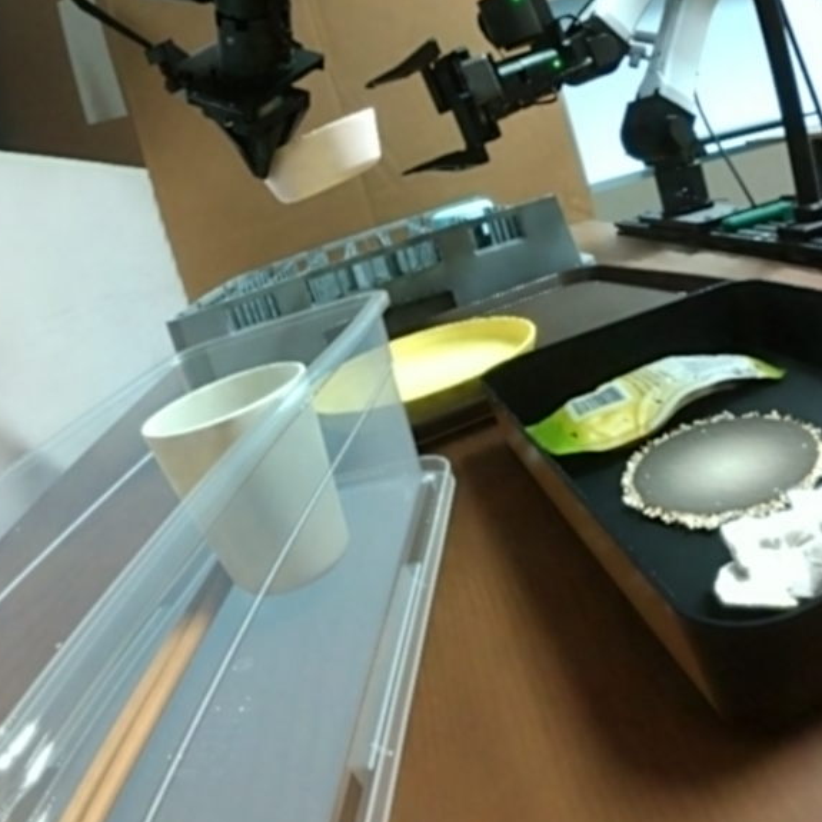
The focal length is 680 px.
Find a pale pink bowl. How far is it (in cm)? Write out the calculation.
Position in the image: (350, 135)
Edges: (267, 183), (377, 134)
Apparent size = sqrt((377 - 267)^2 + (183 - 134)^2) = 120 px
Actual size: about 10.4 cm
Distance from the camera = focal length * actual size / apparent size = 680 * 10.4 / 120 = 58.9 cm
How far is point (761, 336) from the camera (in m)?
0.406
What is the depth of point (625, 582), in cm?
20.6
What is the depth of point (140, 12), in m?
1.099
